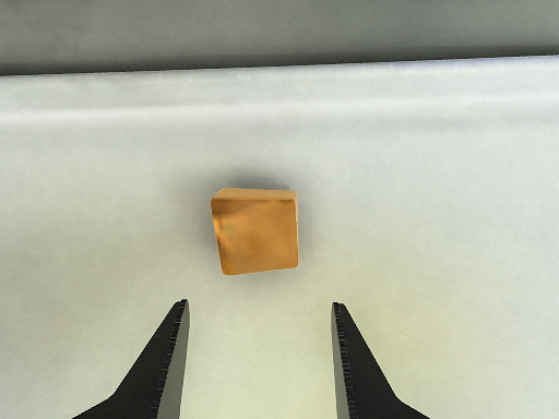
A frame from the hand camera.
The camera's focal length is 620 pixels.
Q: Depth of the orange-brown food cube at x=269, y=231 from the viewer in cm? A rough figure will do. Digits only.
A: 14
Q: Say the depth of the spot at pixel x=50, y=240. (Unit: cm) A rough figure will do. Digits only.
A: 16
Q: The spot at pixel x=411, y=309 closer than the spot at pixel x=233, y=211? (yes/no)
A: No
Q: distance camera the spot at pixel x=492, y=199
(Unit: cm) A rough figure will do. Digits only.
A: 16
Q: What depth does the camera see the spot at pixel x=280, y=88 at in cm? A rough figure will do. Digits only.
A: 15
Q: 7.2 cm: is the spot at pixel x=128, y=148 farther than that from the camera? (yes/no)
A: Yes
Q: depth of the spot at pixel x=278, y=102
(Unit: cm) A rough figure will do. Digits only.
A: 15
